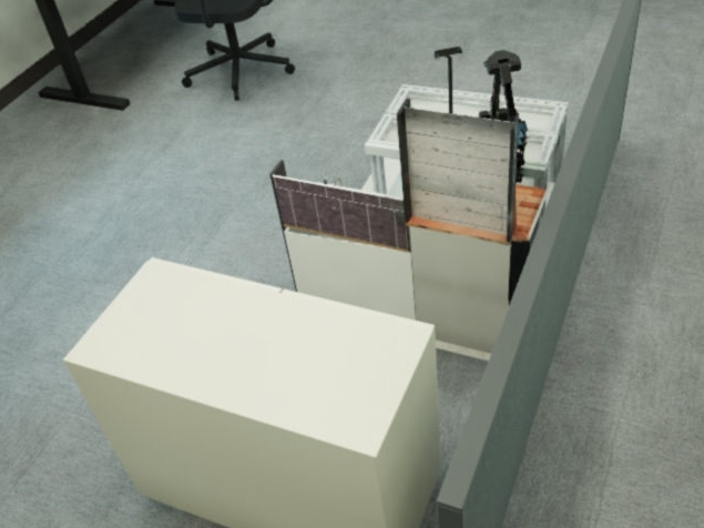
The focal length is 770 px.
sensor-to-spot at (654, 497) distance	2.3 m
relative depth the spot at (563, 366) wrt the spot at (236, 315)	0.6 m
d(the spot at (410, 503), the spot at (64, 505))	1.2 m
depth reading for the spot at (410, 503)	2.1 m
spatial distance the spot at (598, 454) to the spot at (563, 366)	0.4 m
depth at the spot at (64, 505)	2.5 m
the spot at (141, 493) depth value	2.4 m
the spot at (598, 454) distance to camera	2.4 m
